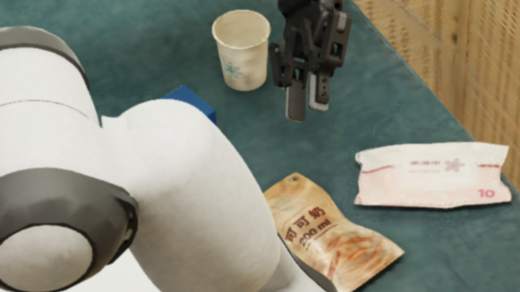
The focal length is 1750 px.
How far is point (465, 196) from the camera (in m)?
2.088
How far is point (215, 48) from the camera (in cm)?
228.6
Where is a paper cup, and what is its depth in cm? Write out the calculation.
Position in the image: (238, 44)
Edge pixels: (241, 9), (241, 91)
Span in the image = 91 - 9 = 82 px
Actual span ≈ 10.3 cm
Distance from the camera = focal length × actual span / span in the image = 1750 × 10.3 / 82 = 219.8 cm
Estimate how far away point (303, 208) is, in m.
2.074
